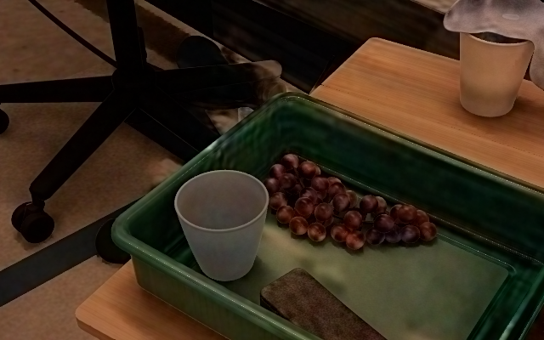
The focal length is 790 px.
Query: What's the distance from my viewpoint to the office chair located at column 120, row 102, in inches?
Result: 60.5 in
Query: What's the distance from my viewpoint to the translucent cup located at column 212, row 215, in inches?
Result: 29.4 in
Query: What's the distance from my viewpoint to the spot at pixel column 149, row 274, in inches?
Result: 27.3 in
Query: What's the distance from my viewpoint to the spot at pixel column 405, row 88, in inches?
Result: 38.9 in
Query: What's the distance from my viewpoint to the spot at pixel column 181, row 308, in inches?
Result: 27.2 in
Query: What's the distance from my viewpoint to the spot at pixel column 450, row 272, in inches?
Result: 28.7 in
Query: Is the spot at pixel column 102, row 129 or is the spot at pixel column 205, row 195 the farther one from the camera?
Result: the spot at pixel column 102, row 129
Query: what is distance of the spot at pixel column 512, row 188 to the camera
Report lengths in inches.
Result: 28.4 in
